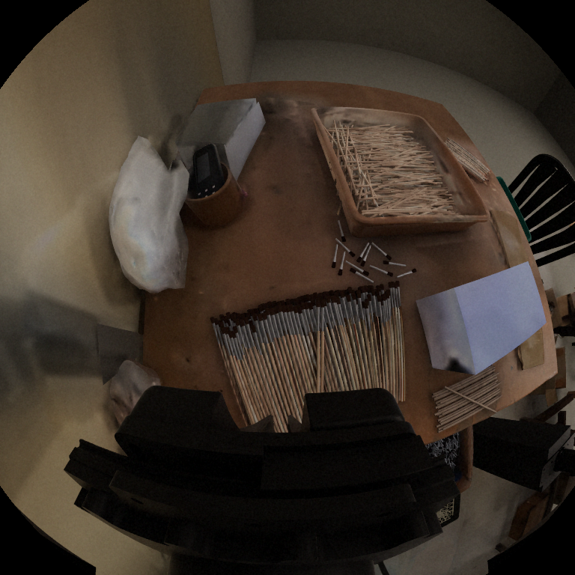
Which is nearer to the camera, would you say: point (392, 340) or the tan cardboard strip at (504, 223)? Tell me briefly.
Depth-wise, of point (392, 340) and the tan cardboard strip at (504, 223), the nearer is point (392, 340).
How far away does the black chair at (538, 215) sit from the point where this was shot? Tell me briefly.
In camera coordinates, the black chair at (538, 215) has a depth of 61.8 cm.
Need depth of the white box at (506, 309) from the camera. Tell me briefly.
The estimated depth of the white box at (506, 309) from the camera is 23.8 cm.
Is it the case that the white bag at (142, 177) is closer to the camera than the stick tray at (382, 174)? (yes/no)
Yes
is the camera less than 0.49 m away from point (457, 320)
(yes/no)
Yes
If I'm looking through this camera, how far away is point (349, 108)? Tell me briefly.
Point (349, 108) lies at roughly 41.3 cm from the camera.
